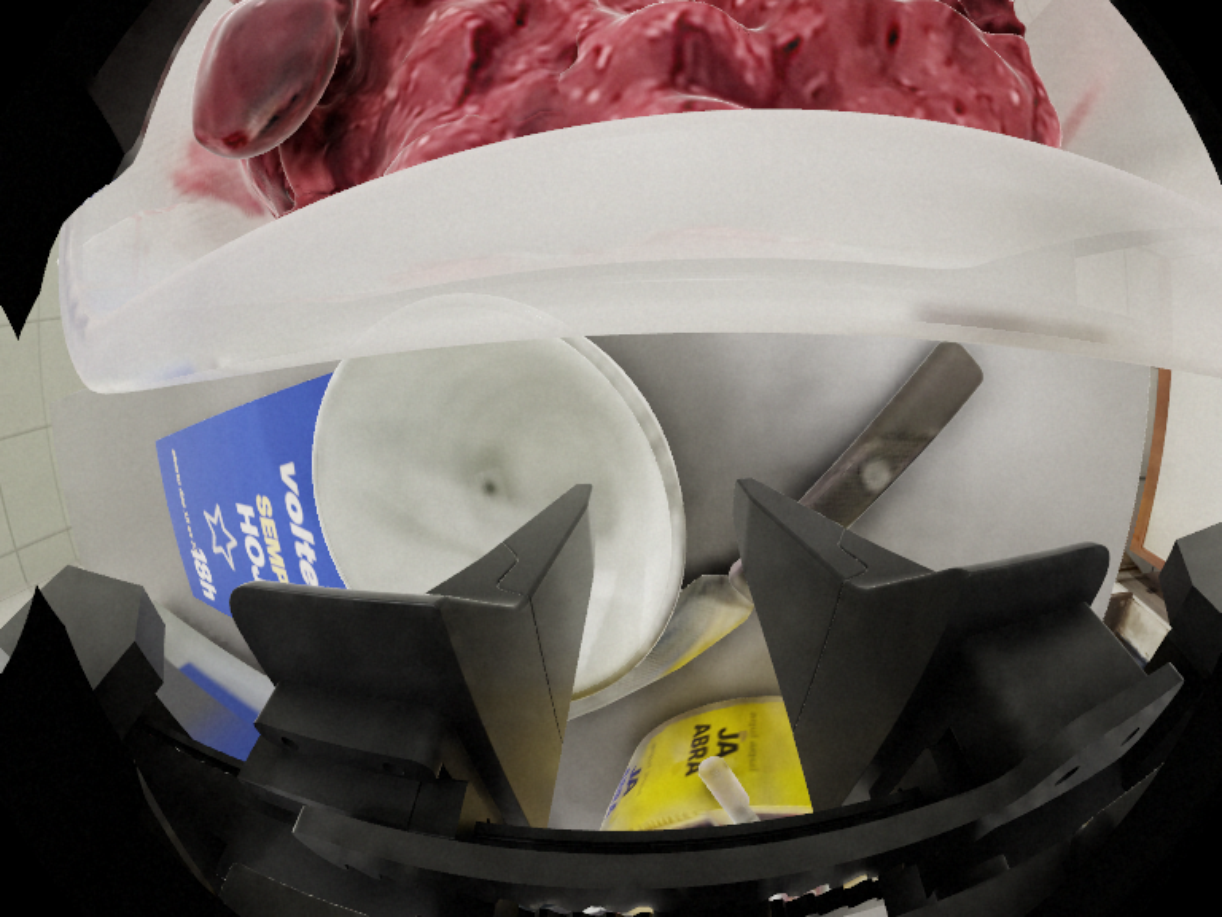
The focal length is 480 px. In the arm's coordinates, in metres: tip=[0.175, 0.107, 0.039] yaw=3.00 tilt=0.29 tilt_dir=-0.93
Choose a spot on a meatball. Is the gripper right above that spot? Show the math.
Meatball: pixel (260, 72)
Spot straight below the gripper: (669, 490)
Offset right in the image ≈ -0.094 m
Offset up in the image ≈ 0.122 m
Image right, in the arm's axes = (cos(yaw), sin(yaw)) = (cos(3.00), sin(3.00)) = (-0.990, 0.141)
Image up, in the arm's axes = (-sin(yaw), cos(yaw)) = (-0.141, -0.990)
Move = offset right × image right + offset up × image up = -0.094 × (-0.990, 0.141) + 0.122 × (-0.141, -0.990) = (0.076, -0.134) m
New position = tip + move = (0.175, 0.107) + (0.076, -0.134) = (0.251, -0.027) m
Distance to move = √(0.076² + (-0.134)²) = 0.154 m
Lined up (within 0.02 m)? 0.154 ≥ 0.02, so no
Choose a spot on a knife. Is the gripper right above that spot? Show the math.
Knife: pixel (880, 448)
Spot straight below the gripper: (669, 490)
Offset right in the image ≈ 0.058 m
Offset up in the image ≈ 0.008 m
Image right, in the arm's axes = (cos(yaw), sin(yaw)) = (cos(3.00), sin(3.00)) = (-0.990, 0.141)
Image up, in the arm's axes = (-sin(yaw), cos(yaw)) = (-0.141, -0.990)
Move = offset right × image right + offset up × image up = 0.058 × (-0.990, 0.141) + 0.008 × (-0.141, -0.990) = (-0.059, 0.000) m
New position = tip + move = (0.175, 0.107) + (-0.059, 0.000) = (0.116, 0.107) m
Distance to move = √((-0.059)² + 0.000²) = 0.059 m
Lined up (within 0.02 m)? 0.059 ≥ 0.02, so no
